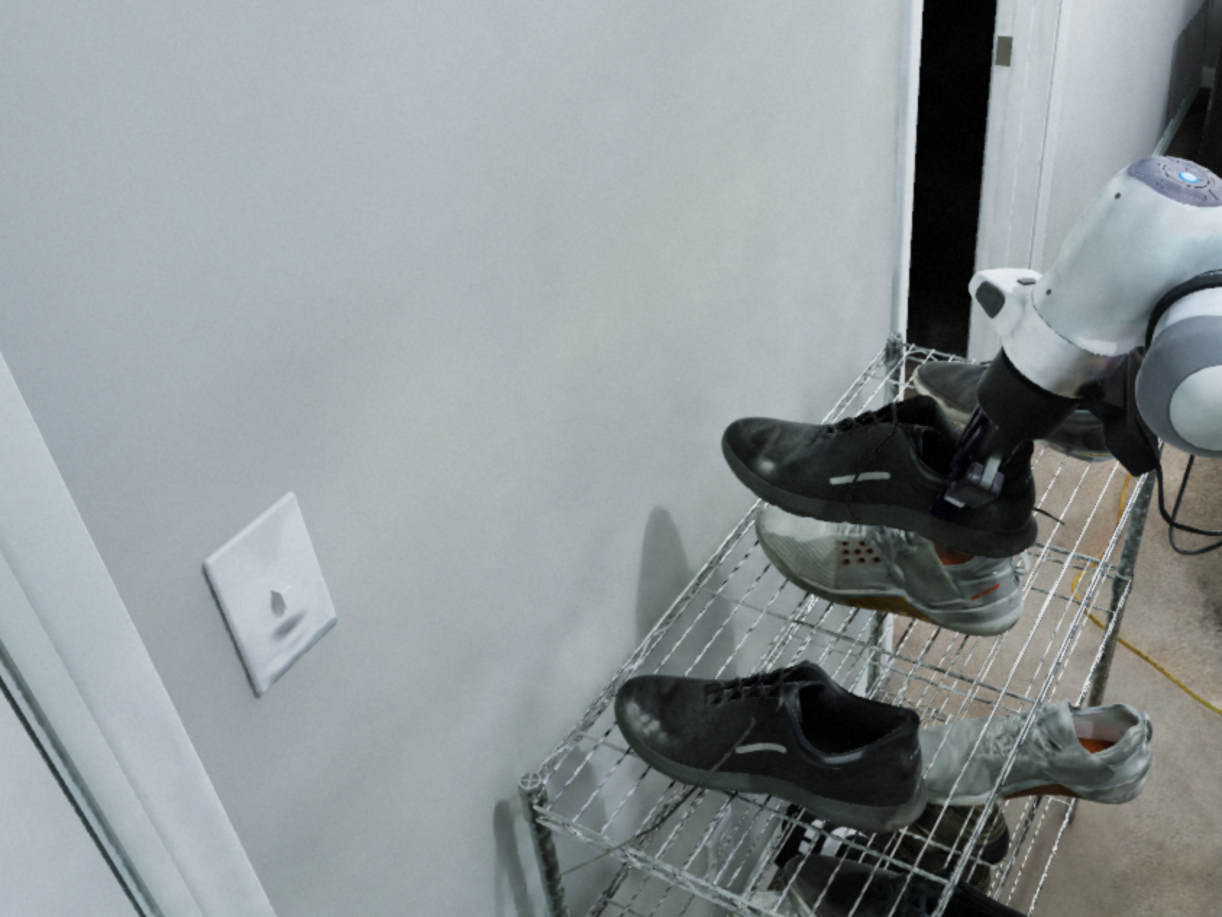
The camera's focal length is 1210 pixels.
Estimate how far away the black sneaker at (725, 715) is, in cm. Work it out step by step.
Physical span ≈ 30.0 cm
Endpoints: (619, 687), (922, 769)
Span in pixels = √((922 - 619)² + (769 - 687)²) = 314 px
Distance = focal length · physical span / span in pixels = 1210 · 30.0 / 314 = 115.6 cm
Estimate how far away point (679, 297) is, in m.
1.254
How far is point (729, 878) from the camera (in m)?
1.897
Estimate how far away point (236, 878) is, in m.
0.837
